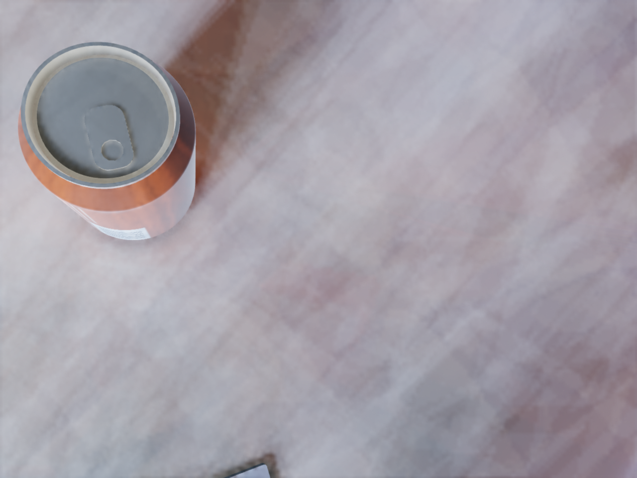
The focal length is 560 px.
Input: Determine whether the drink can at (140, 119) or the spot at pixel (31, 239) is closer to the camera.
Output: the drink can at (140, 119)
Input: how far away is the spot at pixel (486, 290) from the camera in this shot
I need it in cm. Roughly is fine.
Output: 36 centimeters
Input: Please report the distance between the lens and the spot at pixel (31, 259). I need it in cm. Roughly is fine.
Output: 31 centimeters
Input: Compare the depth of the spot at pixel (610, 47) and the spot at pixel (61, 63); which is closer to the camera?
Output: the spot at pixel (61, 63)
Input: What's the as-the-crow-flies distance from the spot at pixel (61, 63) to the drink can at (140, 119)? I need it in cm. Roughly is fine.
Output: 3 centimeters
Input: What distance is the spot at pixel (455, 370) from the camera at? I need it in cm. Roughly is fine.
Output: 35 centimeters
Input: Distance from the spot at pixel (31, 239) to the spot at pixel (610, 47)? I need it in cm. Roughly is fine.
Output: 40 centimeters
